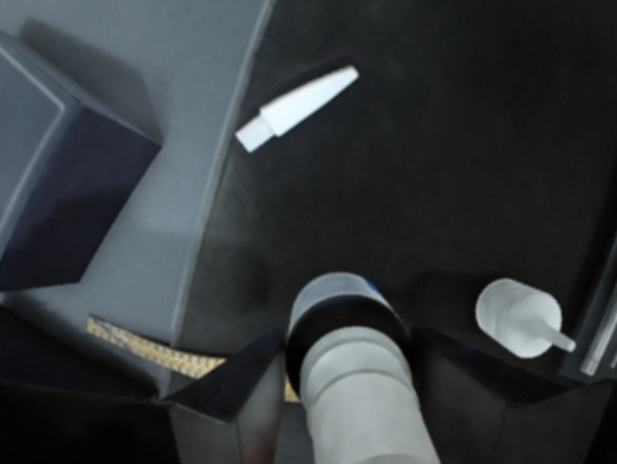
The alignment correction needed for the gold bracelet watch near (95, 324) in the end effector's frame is 12 cm to the left and 3 cm down.
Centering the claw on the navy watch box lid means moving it 10 cm to the left and 5 cm up.
